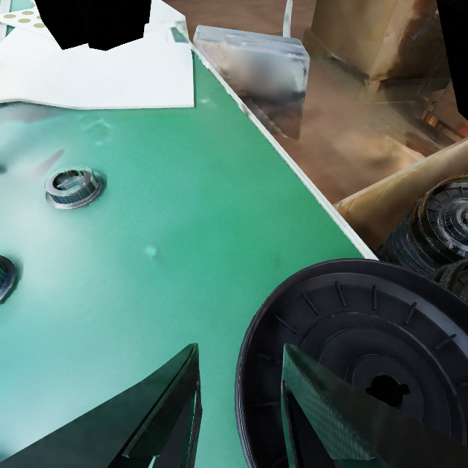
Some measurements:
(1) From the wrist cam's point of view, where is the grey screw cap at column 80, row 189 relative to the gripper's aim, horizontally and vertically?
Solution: The move is 156 mm to the left and 52 mm up.
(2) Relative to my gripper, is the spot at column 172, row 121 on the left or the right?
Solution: The spot at column 172, row 121? left.
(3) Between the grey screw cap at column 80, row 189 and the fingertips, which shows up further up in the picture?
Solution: In the picture, the grey screw cap at column 80, row 189 appears further up.
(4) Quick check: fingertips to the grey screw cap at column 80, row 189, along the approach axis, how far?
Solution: Roughly 184 mm ahead of the tips.
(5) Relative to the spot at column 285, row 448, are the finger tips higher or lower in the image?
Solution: The finger tips are higher in the image.
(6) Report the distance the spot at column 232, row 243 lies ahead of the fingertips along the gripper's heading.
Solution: About 153 mm.
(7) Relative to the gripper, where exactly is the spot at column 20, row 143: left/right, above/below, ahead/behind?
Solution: Approximately 272 mm to the left, 105 mm up and 266 mm forward.
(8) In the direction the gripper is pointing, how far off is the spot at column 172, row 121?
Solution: That'd be 300 mm.
